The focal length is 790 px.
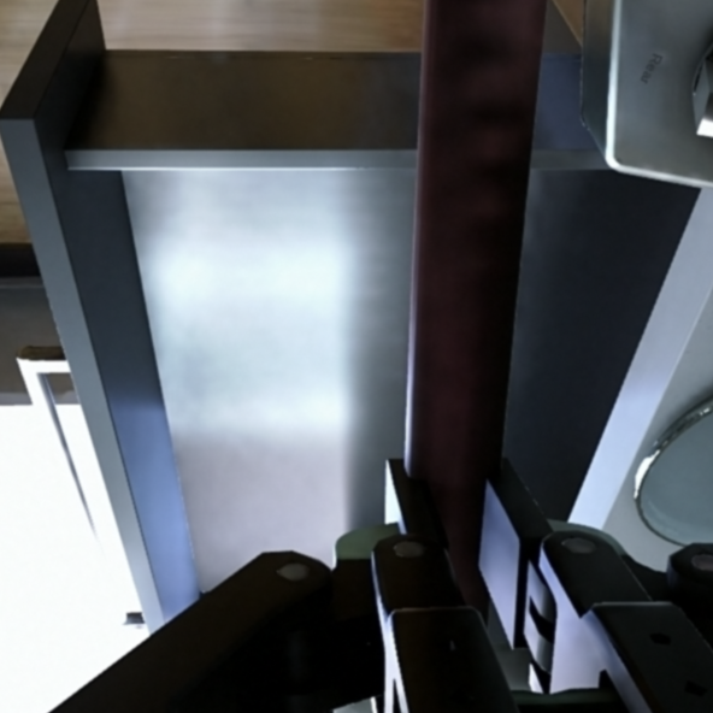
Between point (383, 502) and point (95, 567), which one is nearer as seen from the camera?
point (95, 567)

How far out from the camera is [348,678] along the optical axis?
12.0cm

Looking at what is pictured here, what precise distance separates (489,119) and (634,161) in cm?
21.7

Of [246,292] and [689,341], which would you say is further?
[246,292]

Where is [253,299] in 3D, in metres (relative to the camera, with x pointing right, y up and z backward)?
(-0.078, 0.043, -0.597)

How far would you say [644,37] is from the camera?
11.39 inches

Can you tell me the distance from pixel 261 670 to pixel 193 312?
49.9 centimetres

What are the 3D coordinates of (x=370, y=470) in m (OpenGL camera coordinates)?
(0.013, -0.108, -0.756)

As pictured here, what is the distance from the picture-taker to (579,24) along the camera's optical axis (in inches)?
16.28

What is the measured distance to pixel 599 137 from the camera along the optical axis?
33.1cm

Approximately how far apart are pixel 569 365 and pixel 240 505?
34.3 centimetres

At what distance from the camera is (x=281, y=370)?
653mm

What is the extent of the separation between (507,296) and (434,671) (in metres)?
0.072

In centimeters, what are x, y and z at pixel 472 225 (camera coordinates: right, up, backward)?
(2.0, 2.2, -13.6)

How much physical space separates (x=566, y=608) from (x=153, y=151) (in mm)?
334

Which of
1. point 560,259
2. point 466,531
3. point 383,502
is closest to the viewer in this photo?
point 466,531

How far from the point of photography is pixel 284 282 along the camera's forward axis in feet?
1.928

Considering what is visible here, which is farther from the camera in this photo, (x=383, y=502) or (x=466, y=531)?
(x=383, y=502)

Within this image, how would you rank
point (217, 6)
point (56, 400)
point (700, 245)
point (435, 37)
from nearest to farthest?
point (435, 37) → point (700, 245) → point (217, 6) → point (56, 400)

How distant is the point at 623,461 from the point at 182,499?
1.458ft

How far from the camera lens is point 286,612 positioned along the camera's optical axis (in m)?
0.110

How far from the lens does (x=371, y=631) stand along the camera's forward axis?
11.9cm

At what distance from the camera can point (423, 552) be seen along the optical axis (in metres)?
0.124
